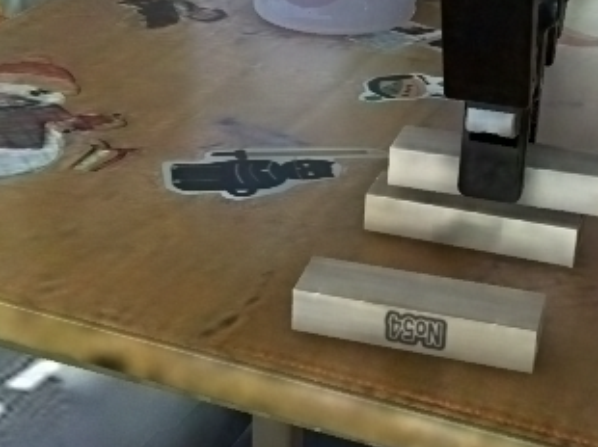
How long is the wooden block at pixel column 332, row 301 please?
76mm
